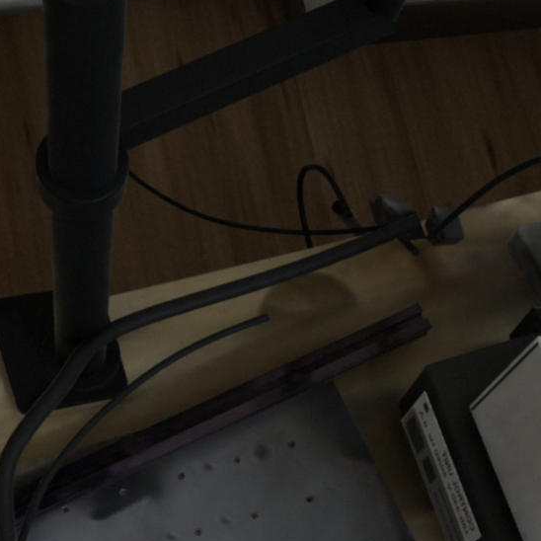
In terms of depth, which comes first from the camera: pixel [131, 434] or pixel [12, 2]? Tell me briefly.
Closer: pixel [131, 434]
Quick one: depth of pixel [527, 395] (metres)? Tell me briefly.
Approximately 0.748 metres.
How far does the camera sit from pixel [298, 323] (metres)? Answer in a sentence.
The depth is 0.947 metres.
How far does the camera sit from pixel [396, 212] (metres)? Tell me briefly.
Roughly 0.944 metres.
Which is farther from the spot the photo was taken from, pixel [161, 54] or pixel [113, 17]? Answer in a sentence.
That's pixel [161, 54].
